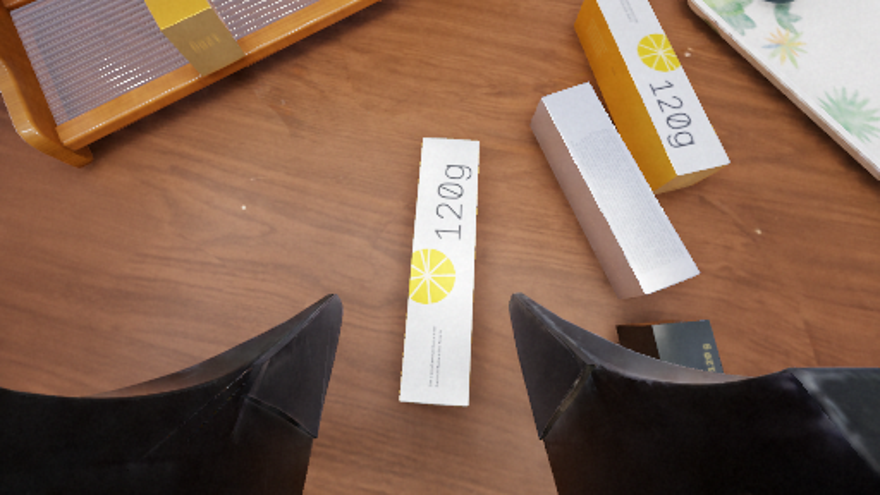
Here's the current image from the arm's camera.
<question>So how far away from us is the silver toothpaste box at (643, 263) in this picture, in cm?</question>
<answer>The picture puts the silver toothpaste box at (643, 263) at a depth of 22.6 cm.</answer>
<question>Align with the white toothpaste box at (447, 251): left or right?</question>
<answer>To reach the white toothpaste box at (447, 251), the hand has to go right.</answer>
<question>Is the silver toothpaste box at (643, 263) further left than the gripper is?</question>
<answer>no</answer>
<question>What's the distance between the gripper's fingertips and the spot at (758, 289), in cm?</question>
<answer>The spot at (758, 289) lies roughly 28.7 cm from the fingertips.</answer>
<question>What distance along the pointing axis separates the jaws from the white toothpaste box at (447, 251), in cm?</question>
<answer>The along-axis distance from the fingertips to the white toothpaste box at (447, 251) works out to 6.6 cm.</answer>
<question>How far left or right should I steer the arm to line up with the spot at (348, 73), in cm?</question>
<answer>The horizontal offset in the image from the tool tip to the spot at (348, 73) is 6.9 cm left.</answer>
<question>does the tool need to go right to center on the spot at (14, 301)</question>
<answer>no</answer>
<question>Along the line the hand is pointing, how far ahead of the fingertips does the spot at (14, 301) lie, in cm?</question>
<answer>In the pointing direction, the distance still to close between the jaws and the spot at (14, 301) is 6.8 cm.</answer>
